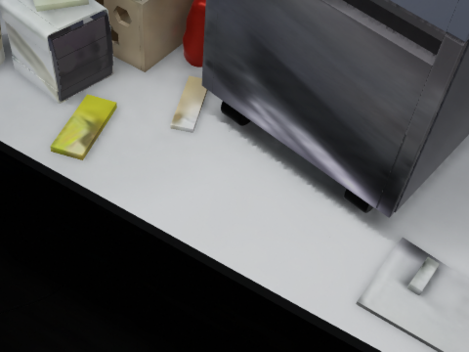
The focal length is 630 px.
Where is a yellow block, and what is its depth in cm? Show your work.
Position in the image: (84, 138)
Opposite edges: (70, 118), (98, 136)
Size in the image = √((98 − 70)² + (136 − 118)²) = 33 px
True size ≈ 5.5 cm
Depth = focal length × true size ÷ size in the image = 630 × 5.5 ÷ 33 = 105.0 cm
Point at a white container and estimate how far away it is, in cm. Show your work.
Position in the image: (86, 50)
Opposite edges: (11, 52), (112, 48)
Size in the image = √((112 − 11)² + (52 − 48)²) = 101 px
True size ≈ 16.3 cm
Depth = focal length × true size ÷ size in the image = 630 × 16.3 ÷ 101 = 101.7 cm
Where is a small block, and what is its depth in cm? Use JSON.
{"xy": [418, 279], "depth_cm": 89.1}
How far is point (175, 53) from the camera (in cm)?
116.3
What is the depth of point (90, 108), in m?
1.021
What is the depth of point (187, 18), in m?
1.111
